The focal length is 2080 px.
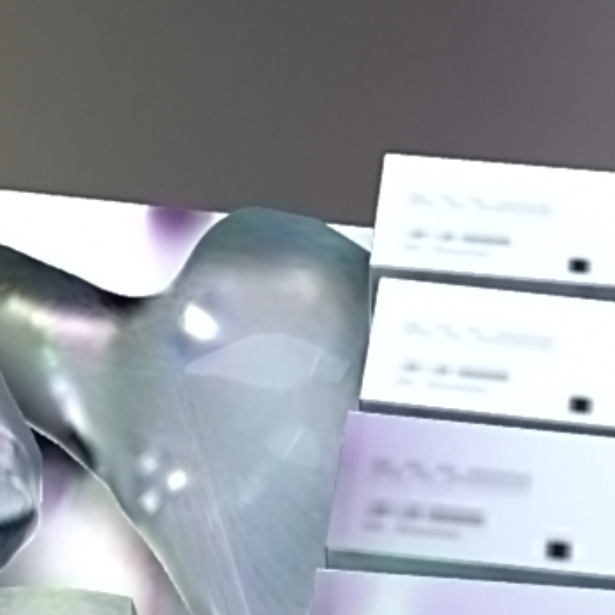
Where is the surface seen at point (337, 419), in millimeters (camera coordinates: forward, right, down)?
(780, 11, 42)

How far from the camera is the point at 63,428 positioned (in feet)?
2.558

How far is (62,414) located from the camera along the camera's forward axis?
0.780 metres

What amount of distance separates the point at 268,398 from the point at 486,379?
0.617ft

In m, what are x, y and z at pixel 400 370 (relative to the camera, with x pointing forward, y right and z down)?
(0.604, 0.027, 0.018)

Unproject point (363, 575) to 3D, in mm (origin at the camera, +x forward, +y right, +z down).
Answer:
(563, 15, 72)

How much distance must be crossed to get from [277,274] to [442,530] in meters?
0.256

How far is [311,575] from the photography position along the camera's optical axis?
2.431 ft

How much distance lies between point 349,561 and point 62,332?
25.2 centimetres

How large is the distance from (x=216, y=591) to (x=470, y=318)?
16.8cm

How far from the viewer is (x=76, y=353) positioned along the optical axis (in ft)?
2.582

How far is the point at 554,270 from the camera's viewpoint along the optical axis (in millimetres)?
625

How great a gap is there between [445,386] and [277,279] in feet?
0.714

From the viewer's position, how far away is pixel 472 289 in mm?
621

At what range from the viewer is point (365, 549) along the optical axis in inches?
22.34

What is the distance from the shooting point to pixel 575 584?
565mm

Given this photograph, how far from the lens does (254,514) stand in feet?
2.446
